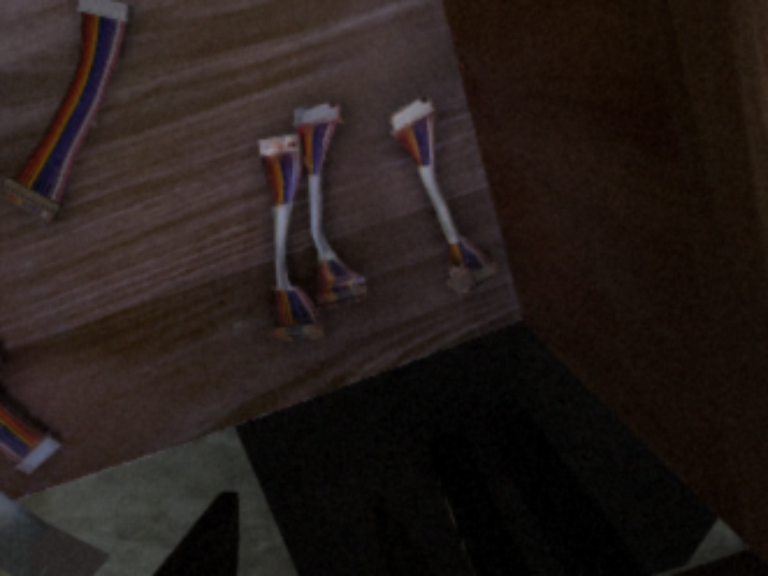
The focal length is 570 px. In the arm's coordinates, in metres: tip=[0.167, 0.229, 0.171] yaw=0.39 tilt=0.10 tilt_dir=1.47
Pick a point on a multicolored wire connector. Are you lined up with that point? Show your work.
Multicolored wire connector: at (31, 444)
Where the gripper would land: (295, 238)
Error right in the image ≈ -0.135 m
Error up in the image ≈ -0.112 m
Image right, in the arm's axes = (cos(yaw), sin(yaw)) = (cos(0.39), sin(0.39)) = (0.925, 0.380)
Image up, in the arm's axes = (-sin(yaw), cos(yaw)) = (-0.380, 0.925)
Move = error right × image right + error up × image up = -0.135 × (0.925, 0.380) + (-0.112) × (-0.380, 0.925) = (-0.082, -0.155) m
New position = tip + move = (0.167, 0.229) + (-0.082, -0.155) = (0.085, 0.074) m
Length of the move = √((-0.082)² + (-0.155)²) = 0.175 m
Lined up (within 0.02 m)? 0.175 ≥ 0.02, so no
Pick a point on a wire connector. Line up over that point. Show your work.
Wire connector: at (288, 154)
Where the gripper would land: (295, 238)
Error right in the image ≈ -0.004 m
Error up in the image ≈ 0.043 m
Image right, in the arm's axes = (cos(yaw), sin(yaw)) = (cos(0.39), sin(0.39)) = (0.925, 0.380)
Image up, in the arm's axes = (-sin(yaw), cos(yaw)) = (-0.380, 0.925)
Move = error right × image right + error up × image up = -0.004 × (0.925, 0.380) + 0.043 × (-0.380, 0.925) = (-0.020, 0.038) m
New position = tip + move = (0.167, 0.229) + (-0.020, 0.038) = (0.147, 0.267) m
Length of the move = √((-0.020)² + 0.038²) = 0.043 m
Lined up already (within 0.02 m)? 0.043 ≥ 0.02, so no
